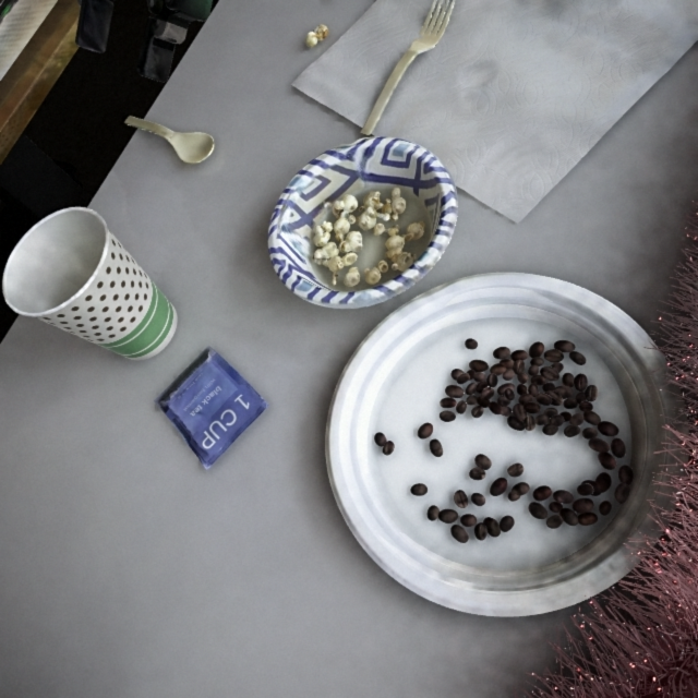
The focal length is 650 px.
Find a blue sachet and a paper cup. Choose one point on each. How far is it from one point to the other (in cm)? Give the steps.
Blue sachet: pixel (206, 383), depth: about 51.1 cm
Paper cup: pixel (61, 284), depth: about 51.9 cm
Difference in the image plane: about 14.0 cm
Depth difference = 51.9 - 51.1 = 0.8 cm
Distance = sqrt(difference in the image plane^2 + depth difference^2) = sqrt(14.0^2 + 0.8^2) = 14.0 cm
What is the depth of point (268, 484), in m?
0.47
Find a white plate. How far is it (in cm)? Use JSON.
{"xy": [374, 384], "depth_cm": 46.1}
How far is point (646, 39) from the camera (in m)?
0.52
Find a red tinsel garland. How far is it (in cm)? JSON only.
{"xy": [674, 661], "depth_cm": 32.6}
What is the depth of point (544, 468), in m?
0.41
